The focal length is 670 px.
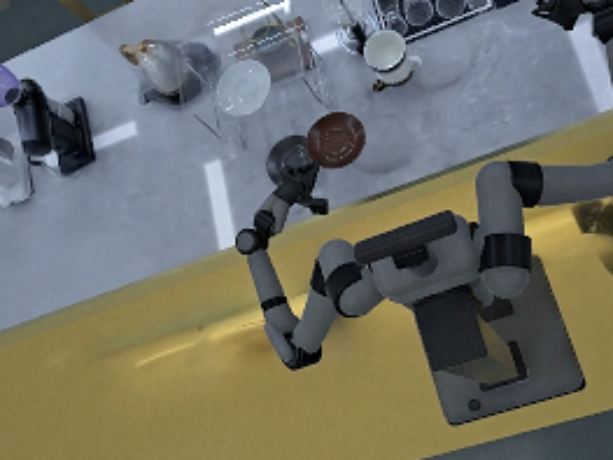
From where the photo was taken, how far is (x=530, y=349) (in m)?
2.144

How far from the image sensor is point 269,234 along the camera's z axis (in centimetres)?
161.3

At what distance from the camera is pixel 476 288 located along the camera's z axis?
4.311ft

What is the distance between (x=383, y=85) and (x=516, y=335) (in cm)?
97.1

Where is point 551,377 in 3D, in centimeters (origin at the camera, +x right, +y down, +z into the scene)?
(79.3, 47.6, 209.9)

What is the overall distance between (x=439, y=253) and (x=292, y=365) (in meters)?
0.482

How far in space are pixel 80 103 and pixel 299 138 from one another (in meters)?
0.758

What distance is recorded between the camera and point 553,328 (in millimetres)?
2135

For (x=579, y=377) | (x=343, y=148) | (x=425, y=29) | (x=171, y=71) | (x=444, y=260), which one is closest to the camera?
(x=444, y=260)

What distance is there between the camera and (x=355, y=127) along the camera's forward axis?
5.504 ft

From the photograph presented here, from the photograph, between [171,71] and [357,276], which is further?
[171,71]

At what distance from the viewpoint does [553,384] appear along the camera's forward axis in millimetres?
2092

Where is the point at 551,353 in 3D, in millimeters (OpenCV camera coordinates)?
(799, 403, 2117)

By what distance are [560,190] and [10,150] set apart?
1.687m

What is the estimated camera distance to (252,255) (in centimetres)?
158.6

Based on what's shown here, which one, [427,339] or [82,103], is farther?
[82,103]

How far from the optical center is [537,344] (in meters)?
2.140
